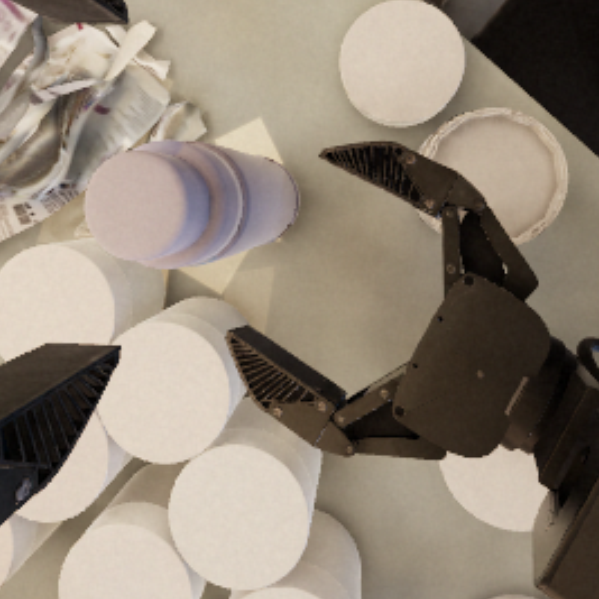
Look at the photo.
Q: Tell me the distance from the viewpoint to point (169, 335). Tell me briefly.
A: The distance from the camera to point (169, 335) is 37.0 cm.
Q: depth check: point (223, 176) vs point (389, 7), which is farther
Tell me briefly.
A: Out of point (223, 176) and point (389, 7), the one further from the camera is point (389, 7).
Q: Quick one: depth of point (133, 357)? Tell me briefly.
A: Point (133, 357) sits 37.8 cm from the camera.
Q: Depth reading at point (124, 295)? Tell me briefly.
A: The depth of point (124, 295) is 38.6 cm.
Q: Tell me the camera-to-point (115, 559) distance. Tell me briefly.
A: Seen from the camera, point (115, 559) lies at a depth of 41.3 cm.
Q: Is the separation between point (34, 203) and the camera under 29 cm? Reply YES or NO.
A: NO
